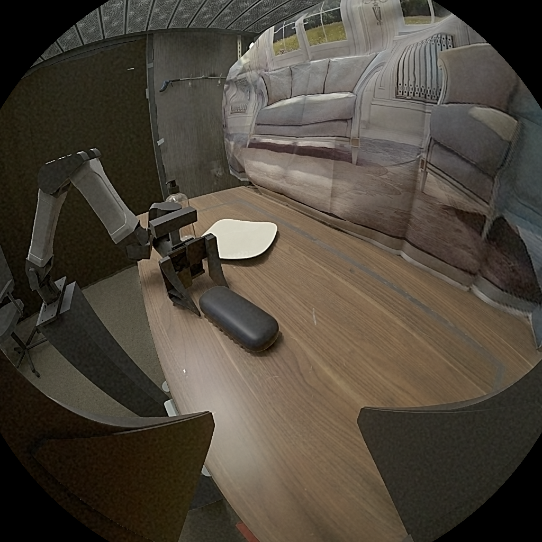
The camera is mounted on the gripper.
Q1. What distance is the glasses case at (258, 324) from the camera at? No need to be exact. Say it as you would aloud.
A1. Thirty-two centimetres

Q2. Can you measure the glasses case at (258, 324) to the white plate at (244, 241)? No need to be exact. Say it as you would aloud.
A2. Thirty-two centimetres

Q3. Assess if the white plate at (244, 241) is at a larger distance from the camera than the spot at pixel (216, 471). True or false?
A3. True

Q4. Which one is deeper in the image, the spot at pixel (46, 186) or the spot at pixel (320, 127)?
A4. The spot at pixel (320, 127)

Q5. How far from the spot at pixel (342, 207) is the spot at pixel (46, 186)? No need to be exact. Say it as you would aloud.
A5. Seventy-three centimetres

